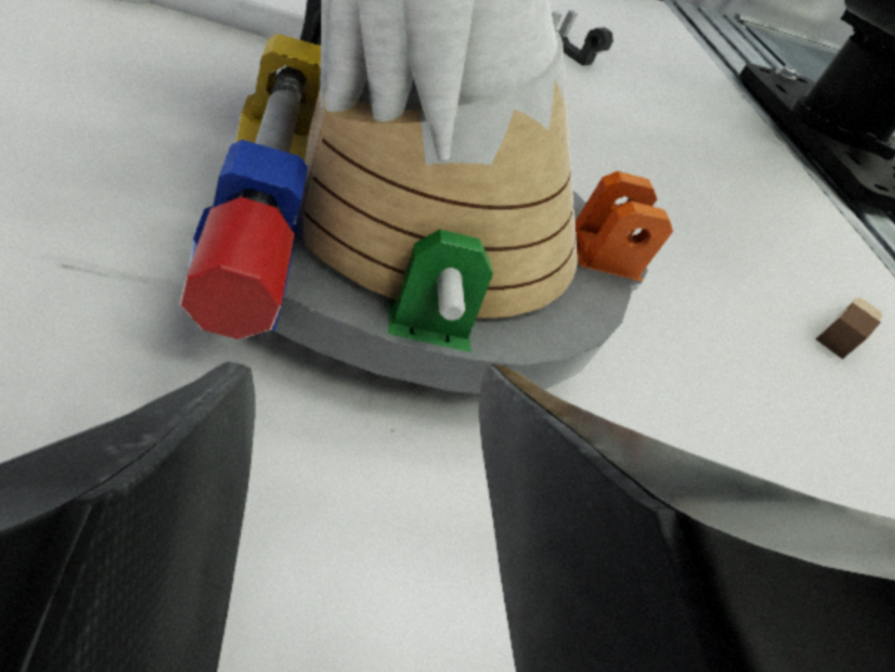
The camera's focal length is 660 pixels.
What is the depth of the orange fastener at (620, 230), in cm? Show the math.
True size ≈ 3.8 cm
Endpoints: (597, 268), (651, 182)
Size in the image = √((651 − 597)² + (268 − 182)²) = 102 px
Distance from the camera = focal length × true size ÷ size in the image = 660 × 3.8 ÷ 102 = 24.6 cm
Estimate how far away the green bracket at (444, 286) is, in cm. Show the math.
True size ≈ 3.3 cm
Endpoints: (428, 337), (461, 235)
Size in the image = √((461 − 428)² + (337 − 235)²) = 107 px
Distance from the camera = focal length × true size ÷ size in the image = 660 × 3.3 ÷ 107 = 20.4 cm
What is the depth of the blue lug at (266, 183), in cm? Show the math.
True size ≈ 2.4 cm
Endpoints: (220, 171), (301, 193)
Size in the image = √((301 − 220)² + (193 − 171)²) = 84 px
Distance from the camera = focal length × true size ÷ size in the image = 660 × 2.4 ÷ 84 = 18.9 cm
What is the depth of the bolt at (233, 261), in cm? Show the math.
True size ≈ 2.4 cm
Endpoints: (196, 251), (286, 275)
Size in the image = √((286 − 196)² + (275 − 251)²) = 93 px
Distance from the camera = focal length × true size ÷ size in the image = 660 × 2.4 ÷ 93 = 17.0 cm
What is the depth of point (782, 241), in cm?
38.3
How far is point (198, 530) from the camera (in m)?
0.080
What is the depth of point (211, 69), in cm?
35.8
